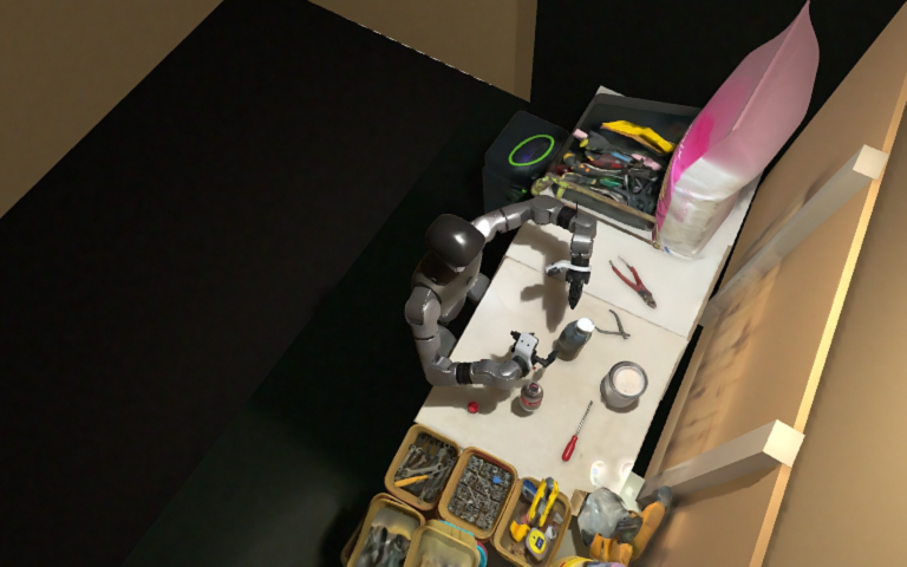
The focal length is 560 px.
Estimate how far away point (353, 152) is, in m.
2.961
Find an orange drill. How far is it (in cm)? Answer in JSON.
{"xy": [646, 526], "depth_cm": 125.5}
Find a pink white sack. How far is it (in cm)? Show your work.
Pixel: (691, 197)
Edges: (706, 104), (773, 156)
Size in pixels = √((773 - 706)² + (156 - 104)²) = 85 px
True size ≈ 22.0 cm
Depth = focal length · true size / size in pixels = 560 · 22.0 / 85 = 144.9 cm
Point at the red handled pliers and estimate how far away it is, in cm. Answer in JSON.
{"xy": [641, 289], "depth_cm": 177.3}
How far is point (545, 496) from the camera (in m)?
1.480
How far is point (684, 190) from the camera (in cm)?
151.7
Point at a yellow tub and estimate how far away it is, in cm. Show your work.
Pixel: (412, 434)
Edges: (405, 501), (439, 433)
Size in pixels = √((439 - 405)² + (501 - 433)²) = 76 px
True size ≈ 20.5 cm
Depth = focal length · true size / size in pixels = 560 · 20.5 / 76 = 151.1 cm
